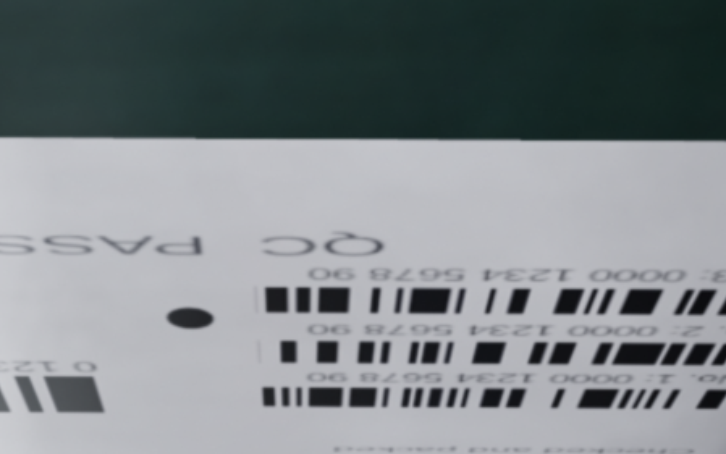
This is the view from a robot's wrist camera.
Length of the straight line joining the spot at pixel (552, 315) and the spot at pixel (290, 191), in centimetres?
~2 centimetres
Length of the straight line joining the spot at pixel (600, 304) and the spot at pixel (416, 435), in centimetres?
~2 centimetres
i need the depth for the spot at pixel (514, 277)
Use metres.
~0.08 metres
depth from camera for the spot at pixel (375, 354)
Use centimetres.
~8 centimetres
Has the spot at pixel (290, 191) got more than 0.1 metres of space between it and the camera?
No
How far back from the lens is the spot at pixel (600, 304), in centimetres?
~8 centimetres
